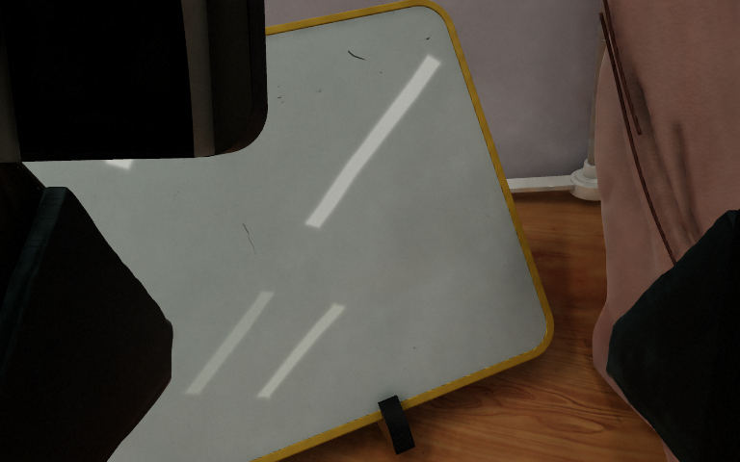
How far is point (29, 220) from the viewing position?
0.065 metres

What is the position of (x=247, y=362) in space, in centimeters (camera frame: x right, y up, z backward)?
(-7.9, -8.4, -32.8)

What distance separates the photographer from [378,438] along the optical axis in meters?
0.364

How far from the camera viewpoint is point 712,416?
2.4 centimetres

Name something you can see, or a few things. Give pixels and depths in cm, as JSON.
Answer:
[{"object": "wire stand", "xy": [394, 427], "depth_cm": 32.9}]

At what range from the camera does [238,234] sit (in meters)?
0.337

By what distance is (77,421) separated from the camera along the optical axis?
0.242 feet

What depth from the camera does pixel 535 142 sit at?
636 millimetres

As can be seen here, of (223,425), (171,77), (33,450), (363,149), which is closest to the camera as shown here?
(171,77)

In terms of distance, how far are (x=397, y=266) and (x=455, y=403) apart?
0.381 ft

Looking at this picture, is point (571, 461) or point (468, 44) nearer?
point (571, 461)

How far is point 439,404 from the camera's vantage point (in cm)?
38.2

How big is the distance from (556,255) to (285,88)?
1.060 ft

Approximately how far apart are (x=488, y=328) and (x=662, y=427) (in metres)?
0.280

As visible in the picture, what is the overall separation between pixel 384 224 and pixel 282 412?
141 mm

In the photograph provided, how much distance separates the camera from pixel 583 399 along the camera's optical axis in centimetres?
37.0

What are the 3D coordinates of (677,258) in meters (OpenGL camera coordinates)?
(0.125, -0.011, -0.208)

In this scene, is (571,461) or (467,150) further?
(467,150)
